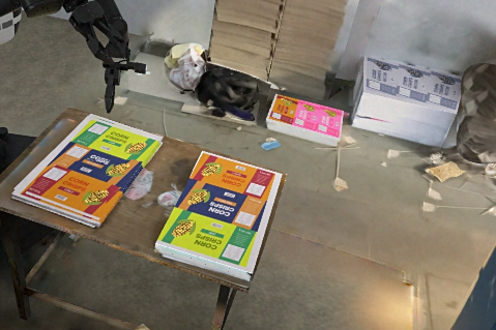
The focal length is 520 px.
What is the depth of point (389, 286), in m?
2.577
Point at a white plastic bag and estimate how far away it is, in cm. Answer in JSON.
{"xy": [194, 60], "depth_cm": 361.3}
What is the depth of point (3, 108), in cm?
317.3
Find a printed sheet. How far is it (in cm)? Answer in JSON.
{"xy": [88, 178], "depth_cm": 180.9}
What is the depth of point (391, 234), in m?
2.855
